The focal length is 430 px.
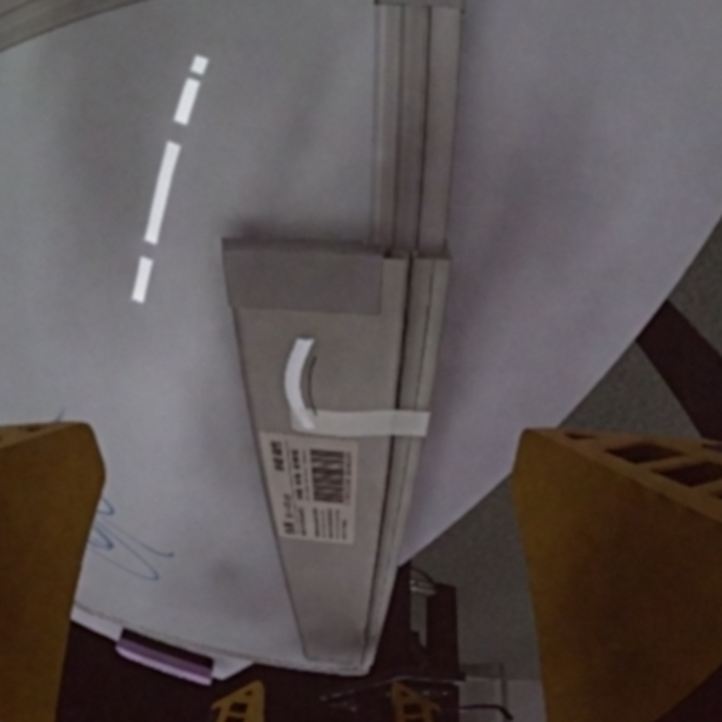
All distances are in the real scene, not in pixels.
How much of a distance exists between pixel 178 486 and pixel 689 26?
0.225m

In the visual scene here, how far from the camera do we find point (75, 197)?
8.9 cm

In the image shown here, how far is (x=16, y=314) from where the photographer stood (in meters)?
0.112

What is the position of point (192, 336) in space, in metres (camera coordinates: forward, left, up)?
(0.112, 0.047, 0.006)

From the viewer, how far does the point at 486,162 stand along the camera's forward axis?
0.295 ft

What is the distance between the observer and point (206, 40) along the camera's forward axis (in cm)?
6.7

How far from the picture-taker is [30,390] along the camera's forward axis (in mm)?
133

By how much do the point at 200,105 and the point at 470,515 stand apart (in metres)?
1.233

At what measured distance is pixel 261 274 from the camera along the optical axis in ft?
0.296

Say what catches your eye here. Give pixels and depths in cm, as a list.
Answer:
- purple whiteboard eraser (127, 646): 34.3 cm
- white whiteboard (200, 282): 10.2 cm

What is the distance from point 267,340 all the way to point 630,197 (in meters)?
0.101

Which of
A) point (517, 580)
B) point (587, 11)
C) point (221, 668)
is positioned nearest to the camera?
point (587, 11)

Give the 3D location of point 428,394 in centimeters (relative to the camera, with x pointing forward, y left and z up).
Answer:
(10.9, -1.8, -0.9)

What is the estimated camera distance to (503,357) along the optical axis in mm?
121

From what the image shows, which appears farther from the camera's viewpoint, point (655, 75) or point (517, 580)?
point (517, 580)

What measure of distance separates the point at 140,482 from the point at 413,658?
1.610m

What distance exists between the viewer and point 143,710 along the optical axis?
79.6 cm

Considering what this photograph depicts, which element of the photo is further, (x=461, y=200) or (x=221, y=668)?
(x=221, y=668)
